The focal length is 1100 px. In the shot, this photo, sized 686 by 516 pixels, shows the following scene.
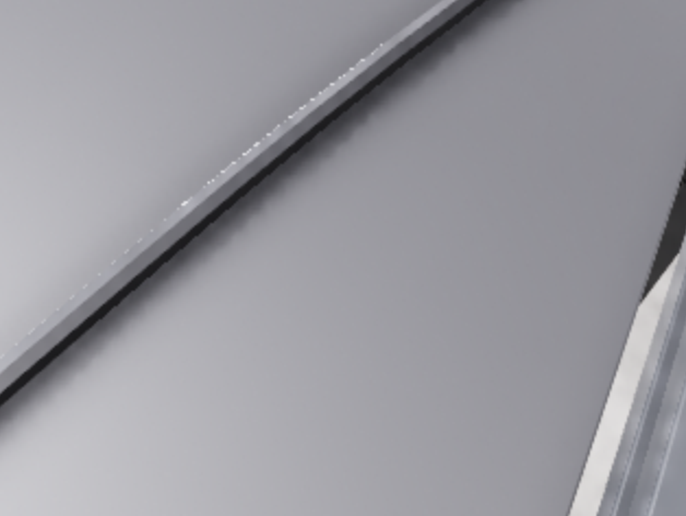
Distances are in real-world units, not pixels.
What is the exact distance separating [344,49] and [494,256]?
0.190 ft

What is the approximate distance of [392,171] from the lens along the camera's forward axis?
8.62 inches

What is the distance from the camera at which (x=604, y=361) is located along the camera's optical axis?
0.20m

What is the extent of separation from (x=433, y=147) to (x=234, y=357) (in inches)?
2.52

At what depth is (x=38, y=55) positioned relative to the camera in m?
0.22

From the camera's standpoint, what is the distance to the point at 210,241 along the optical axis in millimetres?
202

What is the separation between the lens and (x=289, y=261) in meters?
0.20

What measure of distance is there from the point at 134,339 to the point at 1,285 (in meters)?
0.03

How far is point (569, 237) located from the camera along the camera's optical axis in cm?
21.7

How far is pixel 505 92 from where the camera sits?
0.775 ft

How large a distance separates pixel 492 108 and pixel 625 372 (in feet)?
2.94

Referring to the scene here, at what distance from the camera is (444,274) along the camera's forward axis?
0.21m

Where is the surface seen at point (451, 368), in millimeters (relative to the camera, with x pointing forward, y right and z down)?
(196, 19, 19)

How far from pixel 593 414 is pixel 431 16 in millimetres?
91

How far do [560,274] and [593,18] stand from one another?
7.3 centimetres

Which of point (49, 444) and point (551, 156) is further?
point (551, 156)

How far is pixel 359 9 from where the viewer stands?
24.3 centimetres

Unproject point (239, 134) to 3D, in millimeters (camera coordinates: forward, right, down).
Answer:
(218, -21, -24)

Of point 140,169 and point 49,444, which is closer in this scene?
point 49,444

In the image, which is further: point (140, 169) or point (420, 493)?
point (140, 169)

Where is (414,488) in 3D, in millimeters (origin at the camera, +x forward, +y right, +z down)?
(182, 11, 38)
